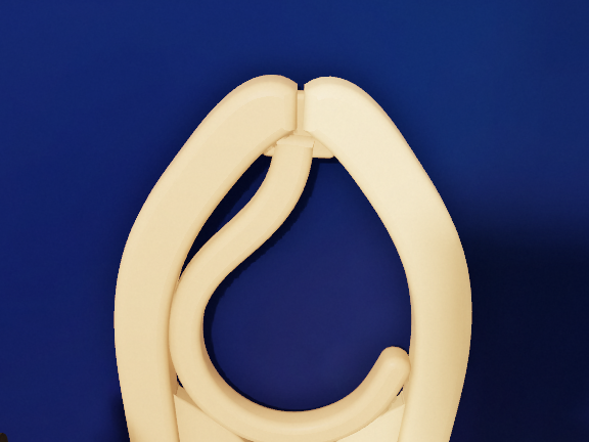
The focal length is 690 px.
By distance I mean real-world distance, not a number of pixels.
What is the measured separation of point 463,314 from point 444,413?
0.078 feet

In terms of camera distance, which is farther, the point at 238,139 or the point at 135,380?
the point at 135,380

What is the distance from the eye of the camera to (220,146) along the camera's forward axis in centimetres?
11.8

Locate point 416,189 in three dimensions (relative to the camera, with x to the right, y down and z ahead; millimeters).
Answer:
(21, -5, 121)

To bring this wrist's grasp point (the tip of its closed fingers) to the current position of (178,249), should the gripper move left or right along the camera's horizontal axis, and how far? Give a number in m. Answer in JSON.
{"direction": "left", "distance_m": 0.020}

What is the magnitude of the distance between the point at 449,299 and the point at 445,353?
12 mm

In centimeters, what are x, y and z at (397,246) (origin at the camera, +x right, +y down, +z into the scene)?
(1.9, 0.5, 12.6)

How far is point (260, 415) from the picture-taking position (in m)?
0.146

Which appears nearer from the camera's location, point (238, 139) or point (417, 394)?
point (238, 139)

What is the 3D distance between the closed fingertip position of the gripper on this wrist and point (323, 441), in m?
0.041

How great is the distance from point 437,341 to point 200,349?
0.047 metres

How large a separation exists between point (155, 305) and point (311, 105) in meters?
0.049

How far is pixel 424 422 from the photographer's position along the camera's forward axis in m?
0.142

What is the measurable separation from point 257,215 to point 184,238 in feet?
0.046

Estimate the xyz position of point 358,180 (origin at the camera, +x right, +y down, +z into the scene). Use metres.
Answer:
(0.011, -0.007, 0.121)

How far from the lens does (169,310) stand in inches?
5.23

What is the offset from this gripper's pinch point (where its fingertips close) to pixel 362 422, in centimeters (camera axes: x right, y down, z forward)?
(1.5, 0.3, 3.7)

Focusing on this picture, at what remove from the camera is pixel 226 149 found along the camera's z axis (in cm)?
11.8

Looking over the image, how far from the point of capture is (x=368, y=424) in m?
0.144

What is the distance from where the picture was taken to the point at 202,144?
4.63 inches

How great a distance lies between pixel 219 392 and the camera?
5.59 inches

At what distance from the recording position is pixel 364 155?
11.8cm

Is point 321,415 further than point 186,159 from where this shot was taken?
Yes
